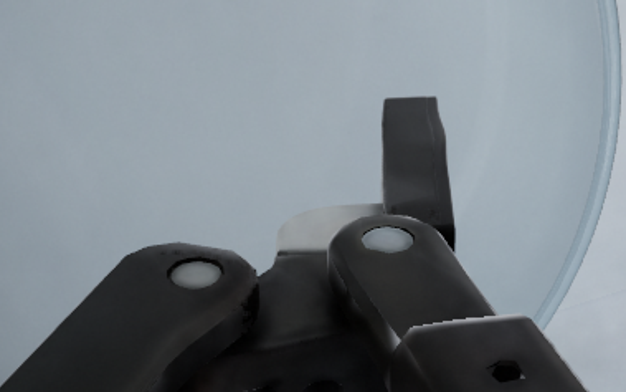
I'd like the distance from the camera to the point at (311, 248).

The depth is 13.3 centimetres.

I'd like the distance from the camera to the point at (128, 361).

The depth is 10.6 centimetres.

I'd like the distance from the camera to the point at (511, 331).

The depth is 10.1 centimetres.

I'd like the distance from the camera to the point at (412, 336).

The depth is 10.1 centimetres.

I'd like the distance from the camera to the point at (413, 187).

The depth is 14.0 centimetres.

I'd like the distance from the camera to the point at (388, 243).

The depth is 12.3 centimetres.

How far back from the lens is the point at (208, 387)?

11.8 centimetres or so.

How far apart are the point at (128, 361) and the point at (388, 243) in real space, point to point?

That's roughly 2.9 centimetres.

